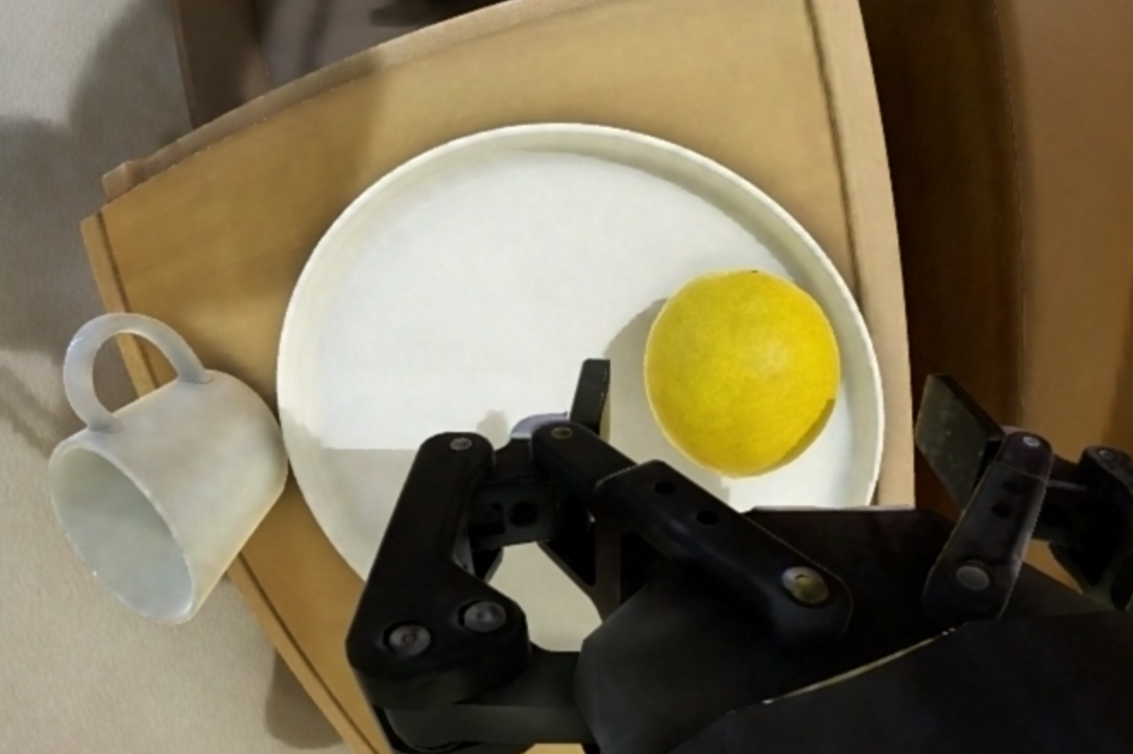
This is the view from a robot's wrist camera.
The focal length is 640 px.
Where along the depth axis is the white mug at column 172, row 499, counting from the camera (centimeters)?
Approximately 18.6 centimeters

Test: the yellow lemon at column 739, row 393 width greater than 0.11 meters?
No

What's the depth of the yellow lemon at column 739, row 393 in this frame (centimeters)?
Approximately 18.6 centimeters

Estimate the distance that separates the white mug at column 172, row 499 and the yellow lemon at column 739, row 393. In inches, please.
Approximately 8.3 inches

